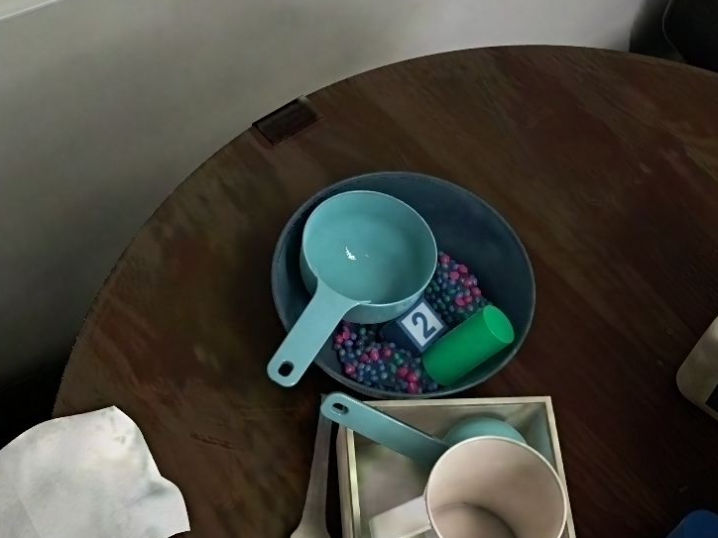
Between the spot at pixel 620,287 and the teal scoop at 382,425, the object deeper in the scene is the spot at pixel 620,287.
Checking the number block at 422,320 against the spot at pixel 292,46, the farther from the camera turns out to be the spot at pixel 292,46.
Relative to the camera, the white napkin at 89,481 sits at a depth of seventy centimetres.
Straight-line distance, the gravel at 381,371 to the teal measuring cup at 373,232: ten centimetres.
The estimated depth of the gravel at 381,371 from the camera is seventy-five centimetres.
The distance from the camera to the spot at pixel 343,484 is sixty-nine centimetres.
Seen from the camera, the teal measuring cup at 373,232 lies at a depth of seventy-nine centimetres.
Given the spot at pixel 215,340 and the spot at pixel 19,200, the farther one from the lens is the spot at pixel 19,200.
